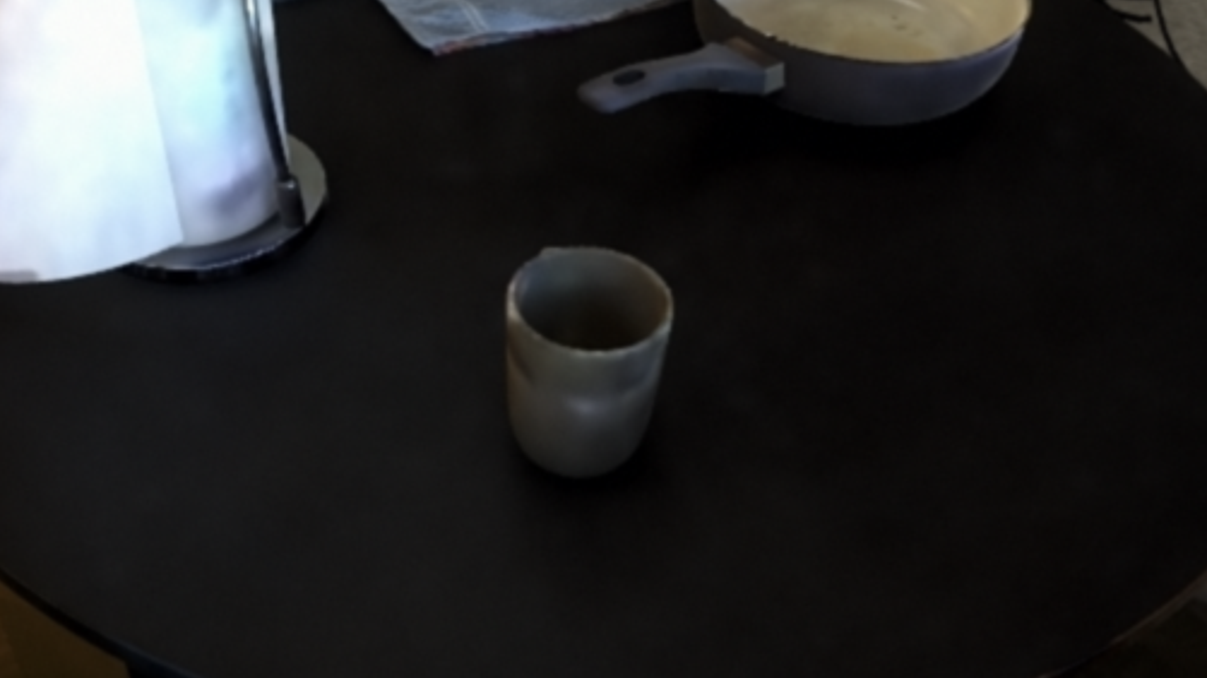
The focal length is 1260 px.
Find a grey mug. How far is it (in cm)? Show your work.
Pixel: (583, 381)
Edges: (590, 247), (590, 476)
Size in the image = 476 - 247 = 229 px
Physical size ≈ 12.5 cm
Depth = focal length · physical size / size in the image = 1260 · 12.5 / 229 = 68.8 cm
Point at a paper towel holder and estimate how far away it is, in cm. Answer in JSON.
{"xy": [308, 212], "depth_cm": 84.8}
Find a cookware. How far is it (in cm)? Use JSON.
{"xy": [914, 49], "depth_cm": 106.0}
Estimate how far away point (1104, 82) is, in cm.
103.9
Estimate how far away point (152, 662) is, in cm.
61.0
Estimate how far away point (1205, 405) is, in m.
0.763
